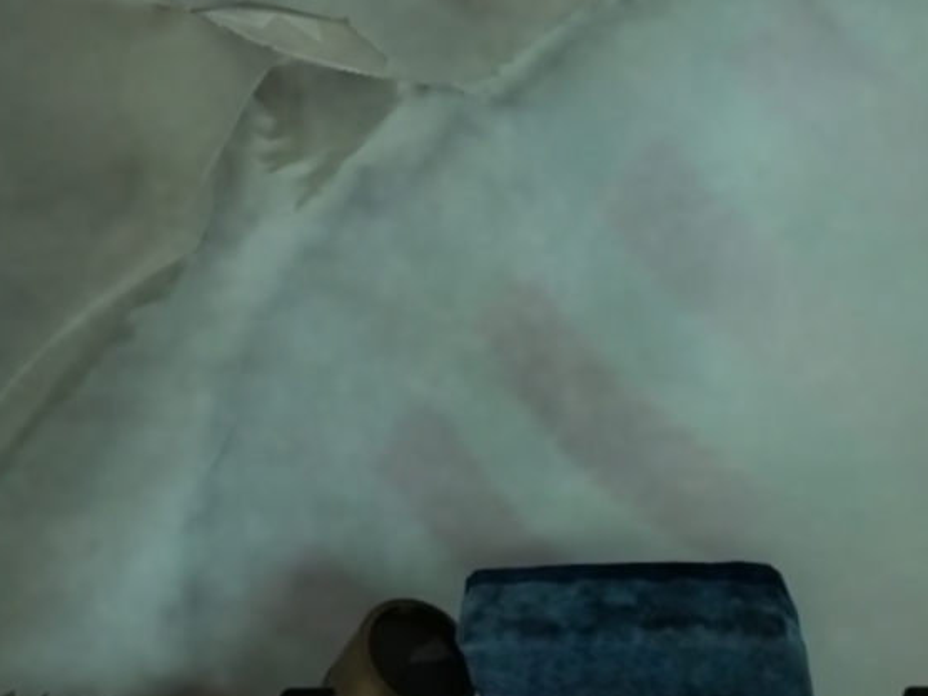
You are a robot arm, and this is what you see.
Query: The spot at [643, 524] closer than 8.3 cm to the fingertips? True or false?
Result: true
